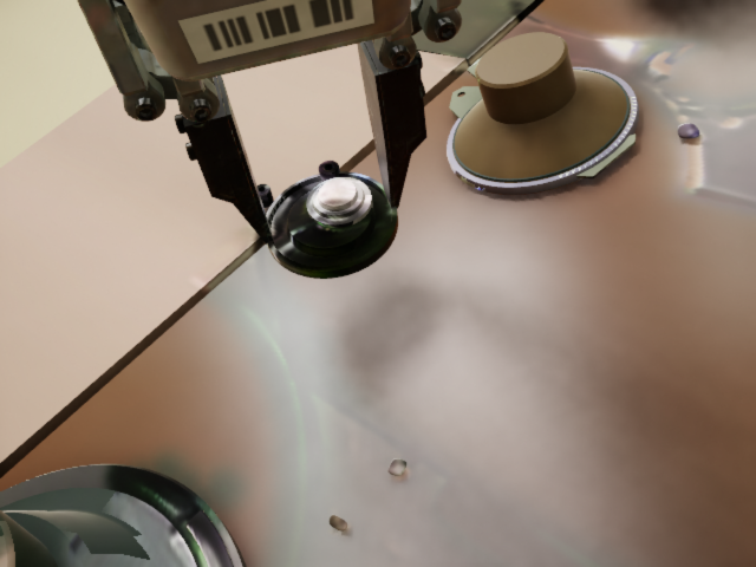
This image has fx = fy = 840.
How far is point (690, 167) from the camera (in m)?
0.273
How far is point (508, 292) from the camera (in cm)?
26.4
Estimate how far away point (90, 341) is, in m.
0.325
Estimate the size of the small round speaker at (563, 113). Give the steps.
Actual size ~ 7.3 cm
Edge pixels: (455, 113), (639, 113)
Apparent size = 639 - 455 = 184 px
